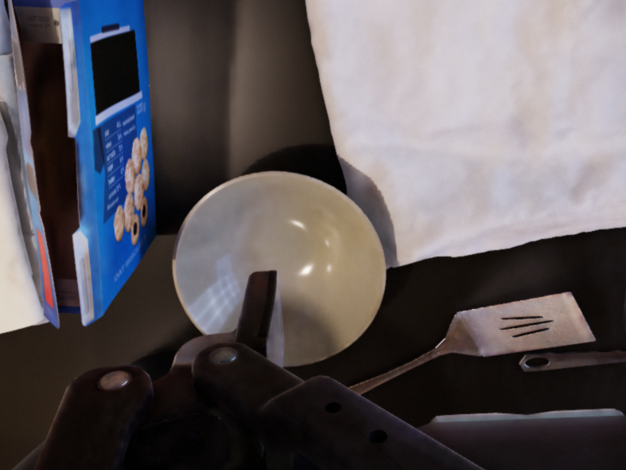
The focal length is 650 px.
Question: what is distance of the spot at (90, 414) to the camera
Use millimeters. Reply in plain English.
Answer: Measured from the camera, the spot at (90, 414) is 102 millimeters away.

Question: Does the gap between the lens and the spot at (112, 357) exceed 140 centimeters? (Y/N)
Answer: N.

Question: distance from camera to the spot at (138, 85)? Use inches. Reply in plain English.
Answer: Along the camera's viewing axis, the spot at (138, 85) is 19.0 inches out.

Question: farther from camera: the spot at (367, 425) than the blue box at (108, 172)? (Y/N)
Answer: N.

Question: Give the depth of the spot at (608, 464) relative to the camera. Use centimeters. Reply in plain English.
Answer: Relative to the camera, the spot at (608, 464) sits at a depth of 8.7 centimeters.

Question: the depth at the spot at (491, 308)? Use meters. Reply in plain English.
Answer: The spot at (491, 308) lies at roughly 0.549 meters from the camera.

